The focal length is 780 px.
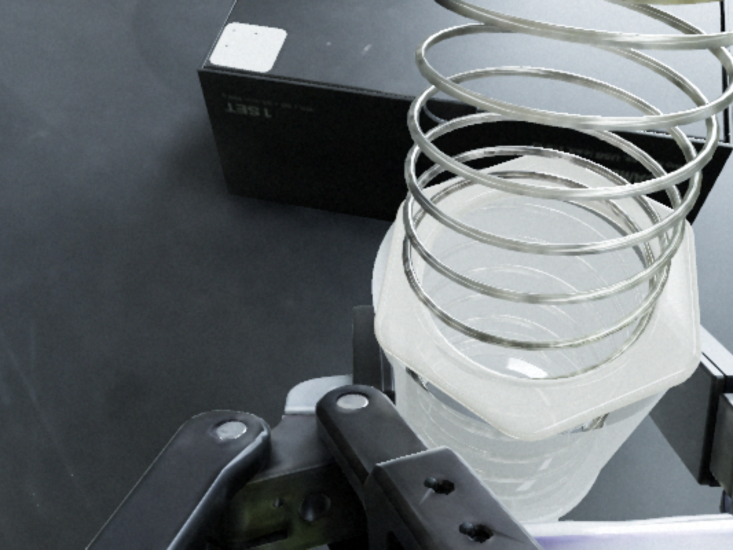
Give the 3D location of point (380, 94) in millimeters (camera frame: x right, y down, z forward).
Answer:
(5, -68, 291)

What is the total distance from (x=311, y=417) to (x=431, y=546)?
46mm

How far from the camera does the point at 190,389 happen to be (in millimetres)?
307

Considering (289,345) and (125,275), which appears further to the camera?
(125,275)

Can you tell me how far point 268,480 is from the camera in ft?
0.368

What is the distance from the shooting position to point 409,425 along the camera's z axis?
113mm

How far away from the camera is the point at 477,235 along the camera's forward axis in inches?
4.22

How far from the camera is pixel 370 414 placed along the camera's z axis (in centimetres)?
11.6

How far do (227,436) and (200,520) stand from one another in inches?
0.69

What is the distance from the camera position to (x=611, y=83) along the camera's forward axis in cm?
29.2

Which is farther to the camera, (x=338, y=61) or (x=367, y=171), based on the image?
(x=367, y=171)

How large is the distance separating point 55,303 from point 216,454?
250mm

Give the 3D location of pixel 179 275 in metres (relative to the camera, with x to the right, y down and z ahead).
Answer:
(-0.082, 0.000, 0.338)

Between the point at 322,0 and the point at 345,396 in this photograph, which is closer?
the point at 345,396

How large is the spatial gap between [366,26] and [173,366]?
15.8 centimetres

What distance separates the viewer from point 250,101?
0.308m

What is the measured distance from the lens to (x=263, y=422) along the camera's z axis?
0.115 meters
